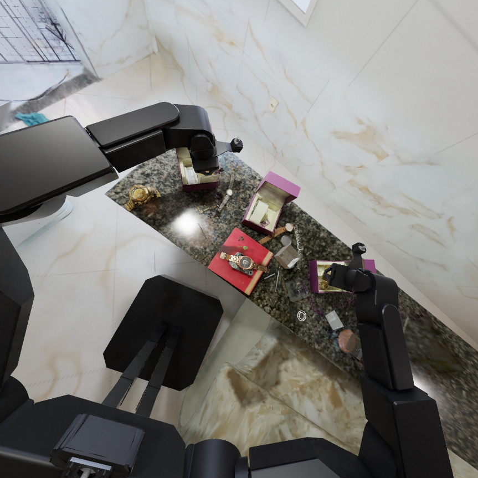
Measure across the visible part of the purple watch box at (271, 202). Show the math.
True size ≈ 19.6 cm
Edge pixels: (257, 229), (285, 178)
Apparent size = √((285 - 257)² + (229 - 178)²) = 58 px
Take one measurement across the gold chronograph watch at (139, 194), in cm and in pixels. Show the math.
True size ≈ 8.6 cm
Edge pixels: (127, 201), (154, 188)
Apparent size = √((154 - 127)² + (201 - 188)²) = 30 px
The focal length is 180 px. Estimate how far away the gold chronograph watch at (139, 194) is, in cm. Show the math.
Distance = focal length · true size / apparent size = 180 · 8.6 / 30 = 51.6 cm
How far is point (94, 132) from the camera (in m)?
0.287
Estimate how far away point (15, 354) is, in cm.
28.6
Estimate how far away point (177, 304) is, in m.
1.304
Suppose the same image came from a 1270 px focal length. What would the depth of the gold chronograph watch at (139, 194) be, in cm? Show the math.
Distance = focal length · true size / apparent size = 1270 · 8.6 / 30 = 364.1 cm
